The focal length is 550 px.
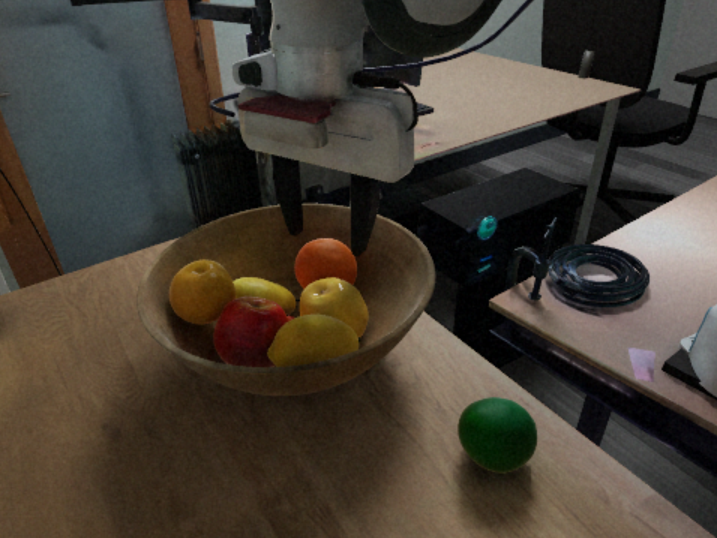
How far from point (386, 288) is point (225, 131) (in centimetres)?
162.8

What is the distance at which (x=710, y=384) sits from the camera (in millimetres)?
768

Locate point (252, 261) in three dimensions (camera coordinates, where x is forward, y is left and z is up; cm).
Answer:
(70.6, 13.8, 1.0)

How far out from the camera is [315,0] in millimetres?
472

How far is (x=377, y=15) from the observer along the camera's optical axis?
0.419 metres

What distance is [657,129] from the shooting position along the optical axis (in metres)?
2.170

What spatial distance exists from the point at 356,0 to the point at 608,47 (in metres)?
1.865

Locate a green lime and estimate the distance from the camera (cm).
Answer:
[506, 429], 47.6 cm

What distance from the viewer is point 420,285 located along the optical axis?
58.5cm

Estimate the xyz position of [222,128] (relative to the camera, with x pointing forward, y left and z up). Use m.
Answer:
(2.106, 0.527, 0.543)

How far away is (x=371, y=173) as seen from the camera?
54.5cm

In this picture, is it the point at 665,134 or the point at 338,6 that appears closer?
the point at 338,6

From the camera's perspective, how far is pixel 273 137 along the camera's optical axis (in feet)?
1.709

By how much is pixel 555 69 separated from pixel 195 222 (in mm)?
1544

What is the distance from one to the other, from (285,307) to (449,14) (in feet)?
1.209

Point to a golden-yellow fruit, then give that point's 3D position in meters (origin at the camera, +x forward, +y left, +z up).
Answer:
(209, 298), at (0.573, 0.159, -0.032)

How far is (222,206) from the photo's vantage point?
2.120 metres

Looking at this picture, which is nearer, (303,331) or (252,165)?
(303,331)

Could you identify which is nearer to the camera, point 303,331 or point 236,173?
point 303,331
